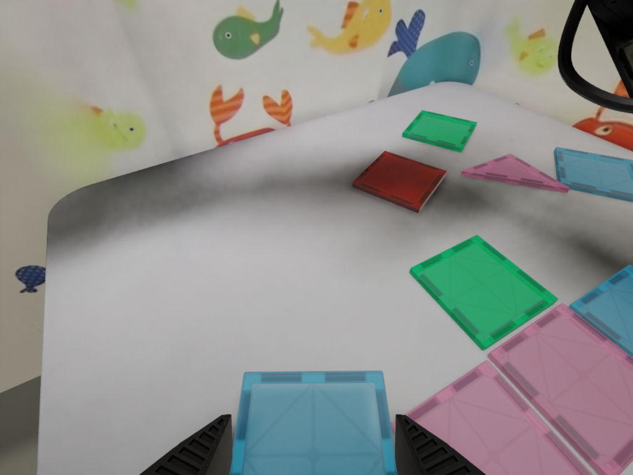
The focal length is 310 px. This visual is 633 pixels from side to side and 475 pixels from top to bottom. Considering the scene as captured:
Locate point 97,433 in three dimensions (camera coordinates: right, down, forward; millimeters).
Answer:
(-126, 113, 178)

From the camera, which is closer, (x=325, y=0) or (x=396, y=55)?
(x=325, y=0)

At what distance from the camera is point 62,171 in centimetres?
33.0

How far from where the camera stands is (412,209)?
301mm

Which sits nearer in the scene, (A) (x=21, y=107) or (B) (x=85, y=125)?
(A) (x=21, y=107)

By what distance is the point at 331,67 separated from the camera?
1.323ft

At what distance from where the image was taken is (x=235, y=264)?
26.2 centimetres

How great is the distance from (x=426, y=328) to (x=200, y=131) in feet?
1.065

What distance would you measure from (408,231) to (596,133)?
32.2 centimetres

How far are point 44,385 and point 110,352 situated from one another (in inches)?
1.56

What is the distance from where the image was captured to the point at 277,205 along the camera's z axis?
0.313 metres

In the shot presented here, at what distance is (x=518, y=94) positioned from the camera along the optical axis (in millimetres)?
461

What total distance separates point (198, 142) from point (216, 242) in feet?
0.541

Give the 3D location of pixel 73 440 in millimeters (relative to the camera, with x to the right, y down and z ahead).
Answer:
(-139, 116, 176)

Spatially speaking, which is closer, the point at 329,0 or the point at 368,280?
the point at 368,280

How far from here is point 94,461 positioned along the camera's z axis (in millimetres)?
169

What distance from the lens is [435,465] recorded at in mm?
112

